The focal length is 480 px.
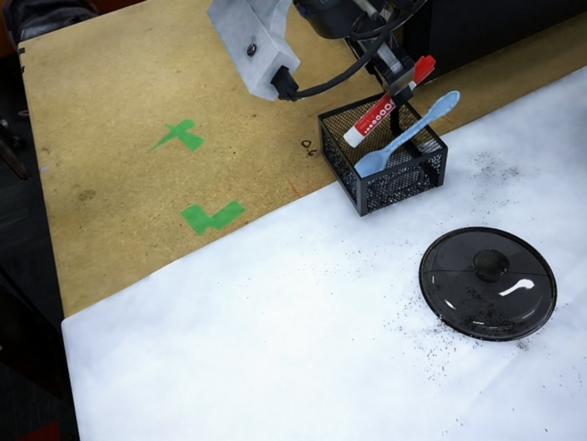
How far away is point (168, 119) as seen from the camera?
0.667 meters

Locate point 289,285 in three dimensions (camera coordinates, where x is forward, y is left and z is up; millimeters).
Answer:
(478, 4, -65)

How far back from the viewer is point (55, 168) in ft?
2.079

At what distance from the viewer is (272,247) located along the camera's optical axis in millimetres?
508

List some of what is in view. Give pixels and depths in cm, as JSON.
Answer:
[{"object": "red marker", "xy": [359, 134], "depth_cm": 51.8}, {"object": "black box", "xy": [360, 184], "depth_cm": 47.3}, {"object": "black pot lid", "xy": [461, 284], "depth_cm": 43.3}, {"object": "light blue spoon", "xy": [446, 102], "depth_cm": 49.4}]

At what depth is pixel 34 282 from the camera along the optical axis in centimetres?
144.1

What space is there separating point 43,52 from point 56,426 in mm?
862

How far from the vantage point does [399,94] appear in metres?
0.488

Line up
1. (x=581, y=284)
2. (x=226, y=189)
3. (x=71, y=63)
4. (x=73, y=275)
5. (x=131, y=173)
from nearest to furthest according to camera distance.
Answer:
(x=581, y=284) → (x=73, y=275) → (x=226, y=189) → (x=131, y=173) → (x=71, y=63)

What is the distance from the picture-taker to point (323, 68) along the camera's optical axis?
695mm

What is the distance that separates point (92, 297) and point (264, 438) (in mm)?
236

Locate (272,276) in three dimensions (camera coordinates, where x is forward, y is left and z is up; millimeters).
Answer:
(487, 22, -57)

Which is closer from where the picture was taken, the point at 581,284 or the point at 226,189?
the point at 581,284

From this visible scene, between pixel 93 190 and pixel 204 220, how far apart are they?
15.9 centimetres

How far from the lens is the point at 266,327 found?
0.454 meters

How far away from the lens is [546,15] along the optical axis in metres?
0.627

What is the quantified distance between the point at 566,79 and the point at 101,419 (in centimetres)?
65.0

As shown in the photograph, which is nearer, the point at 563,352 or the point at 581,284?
the point at 563,352
